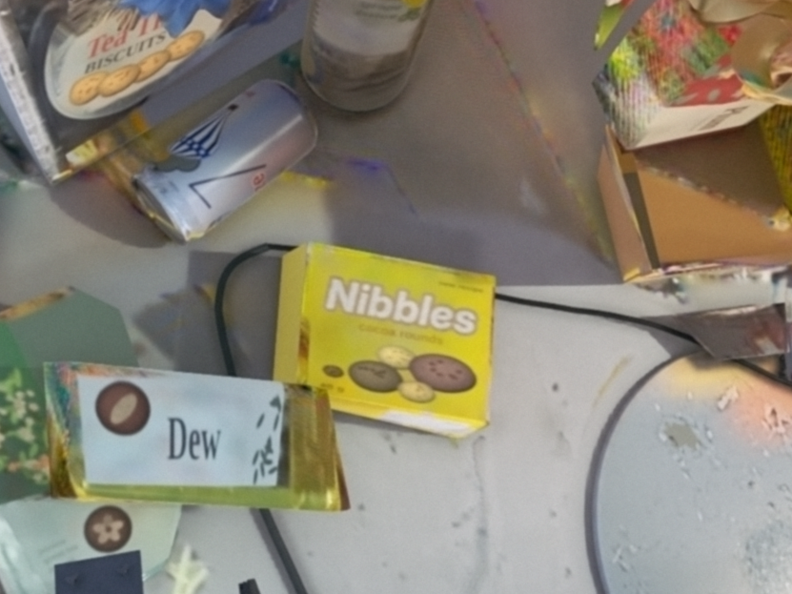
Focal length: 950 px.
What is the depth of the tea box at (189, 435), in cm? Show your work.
Physical size ≈ 14.7 cm
Endpoints: (47, 430), (337, 442)
Size in the image = √((337 − 47)² + (442 − 430)²) = 290 px
Distance = focal length × physical size ÷ size in the image = 950 × 14.7 ÷ 290 = 48.2 cm
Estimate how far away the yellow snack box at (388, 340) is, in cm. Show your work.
Physical size ≈ 13.5 cm
Endpoints: (277, 320), (491, 360)
Size in the image = √((491 − 277)² + (360 − 320)²) = 218 px
Distance = focal length × physical size ÷ size in the image = 950 × 13.5 ÷ 218 = 58.8 cm
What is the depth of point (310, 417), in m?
0.501
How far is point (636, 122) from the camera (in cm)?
54.2
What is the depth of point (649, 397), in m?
0.617
